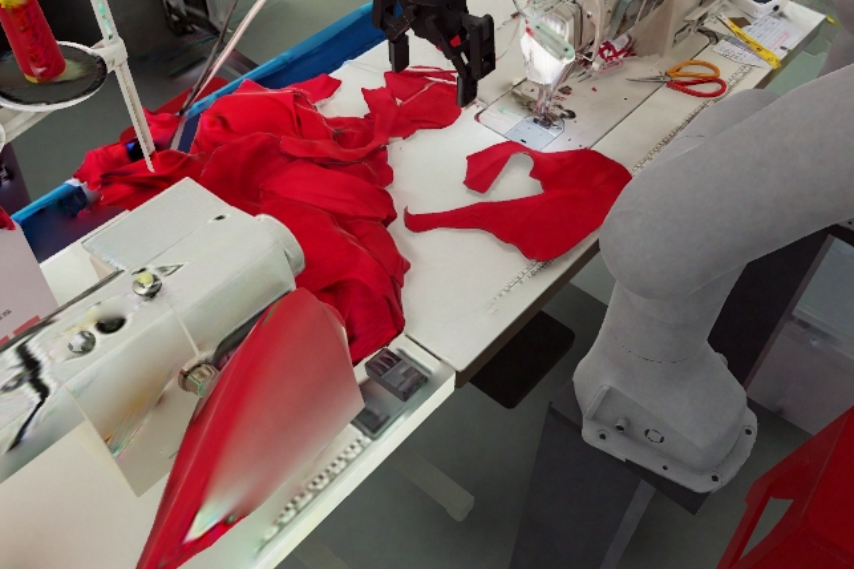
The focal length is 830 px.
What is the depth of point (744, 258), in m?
0.674
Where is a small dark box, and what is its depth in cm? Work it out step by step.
Position in the image: (389, 375)
Endpoints: (371, 357), (417, 390)
Apparent span = √((417 − 371)² + (390 − 357)²) = 57 px
Actual span ≈ 6.8 cm
Depth = focal length × actual span / apparent span = 830 × 6.8 / 57 = 99.0 cm
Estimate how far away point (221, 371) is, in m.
0.832
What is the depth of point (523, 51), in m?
1.218
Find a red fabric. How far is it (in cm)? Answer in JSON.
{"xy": [238, 157], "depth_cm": 110.3}
